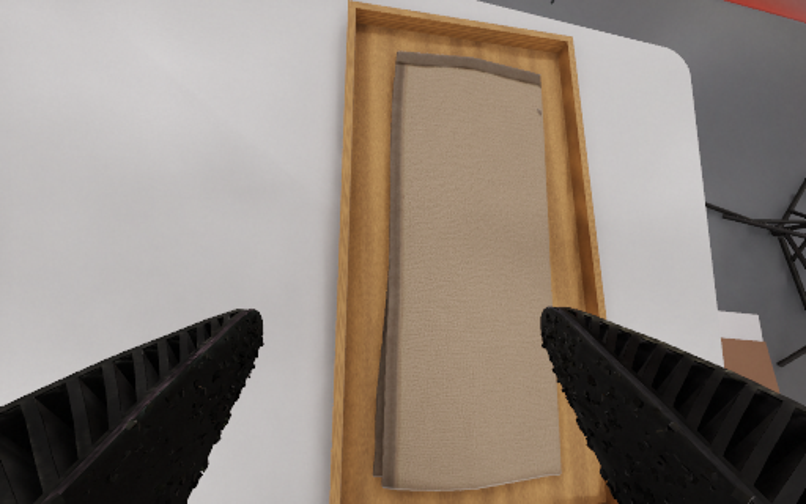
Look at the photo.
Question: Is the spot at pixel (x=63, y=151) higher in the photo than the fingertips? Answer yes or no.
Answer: Yes.

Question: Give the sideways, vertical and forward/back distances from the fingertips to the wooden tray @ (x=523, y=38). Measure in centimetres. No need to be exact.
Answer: 14 centimeters to the right / 9 centimeters up / 35 centimeters forward.

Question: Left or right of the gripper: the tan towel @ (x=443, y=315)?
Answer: Right.

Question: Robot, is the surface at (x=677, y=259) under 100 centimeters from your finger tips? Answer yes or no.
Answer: Yes.

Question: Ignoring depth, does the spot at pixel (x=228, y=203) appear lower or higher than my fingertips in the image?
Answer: Higher.

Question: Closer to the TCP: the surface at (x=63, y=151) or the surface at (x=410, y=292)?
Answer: The surface at (x=410, y=292).

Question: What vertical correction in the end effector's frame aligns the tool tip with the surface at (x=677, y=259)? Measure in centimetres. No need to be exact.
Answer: 13 centimeters down.

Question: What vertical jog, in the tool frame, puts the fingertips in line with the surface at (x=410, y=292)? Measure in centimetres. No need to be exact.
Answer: 12 centimeters down.

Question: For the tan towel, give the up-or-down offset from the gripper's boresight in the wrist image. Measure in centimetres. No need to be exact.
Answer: 13 centimeters down.

